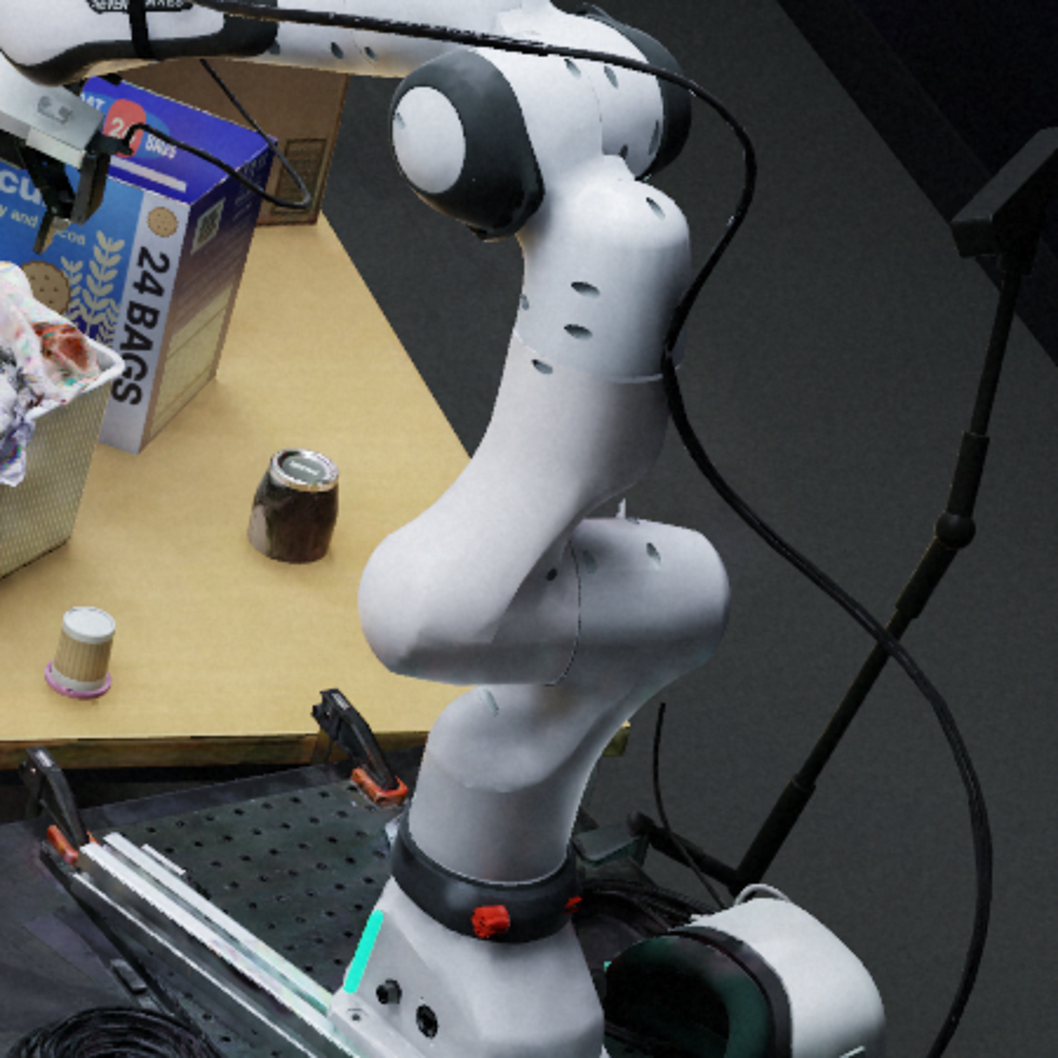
To grasp the dark brown cylinder, the gripper must open about 0.2 feet.
